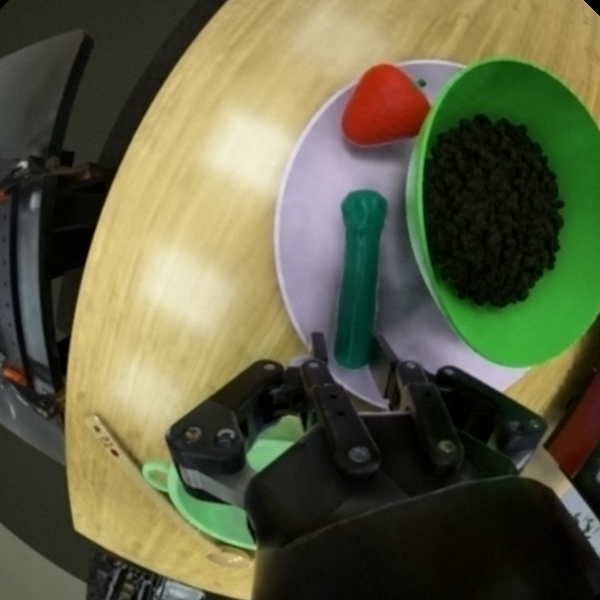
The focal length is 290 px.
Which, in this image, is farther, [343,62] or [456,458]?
[343,62]

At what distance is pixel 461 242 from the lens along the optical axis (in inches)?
5.42

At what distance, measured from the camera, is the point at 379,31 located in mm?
131

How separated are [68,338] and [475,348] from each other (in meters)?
0.497

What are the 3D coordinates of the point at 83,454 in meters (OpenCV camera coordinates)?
(-0.252, 0.179, 0.235)

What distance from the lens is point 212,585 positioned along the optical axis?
0.344 metres

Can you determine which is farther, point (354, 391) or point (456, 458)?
point (354, 391)

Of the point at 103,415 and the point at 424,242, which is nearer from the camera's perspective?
the point at 424,242

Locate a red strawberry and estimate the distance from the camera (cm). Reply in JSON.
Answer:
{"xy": [374, 121], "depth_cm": 11.9}

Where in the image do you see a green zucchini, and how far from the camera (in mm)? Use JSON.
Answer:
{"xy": [355, 354], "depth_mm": 159}

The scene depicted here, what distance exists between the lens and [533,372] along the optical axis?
0.671 ft

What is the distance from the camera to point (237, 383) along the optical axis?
101 millimetres

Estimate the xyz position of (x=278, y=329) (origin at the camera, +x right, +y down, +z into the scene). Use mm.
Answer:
(-14, 19, 189)

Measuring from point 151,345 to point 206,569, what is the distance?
0.439 m

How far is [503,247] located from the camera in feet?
0.458

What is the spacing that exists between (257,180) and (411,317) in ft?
0.434

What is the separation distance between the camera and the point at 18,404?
26.9 cm

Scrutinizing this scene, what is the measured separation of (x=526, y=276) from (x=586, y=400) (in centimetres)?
16.7

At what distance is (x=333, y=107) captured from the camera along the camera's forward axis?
0.135 meters
